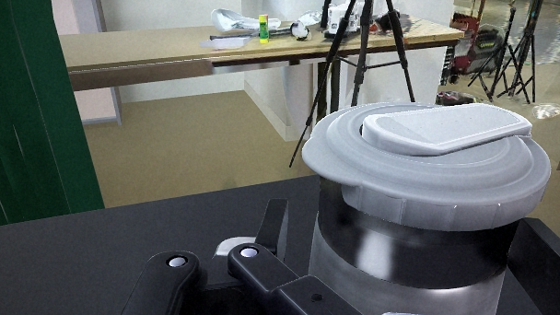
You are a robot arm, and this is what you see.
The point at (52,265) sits 46.2 cm from the camera.
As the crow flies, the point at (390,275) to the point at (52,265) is 44.0 cm.
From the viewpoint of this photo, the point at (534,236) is 13.4 cm away.
